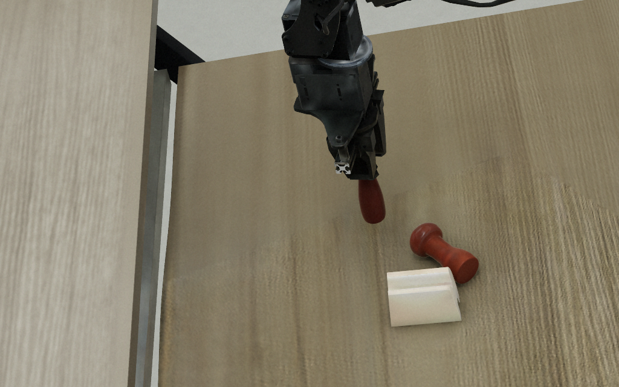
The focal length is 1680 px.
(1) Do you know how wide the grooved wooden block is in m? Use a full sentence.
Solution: Width-wise, the grooved wooden block comes in at 0.05 metres.
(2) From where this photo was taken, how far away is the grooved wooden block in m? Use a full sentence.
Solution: Along the camera's viewing axis, the grooved wooden block is 1.23 metres out.
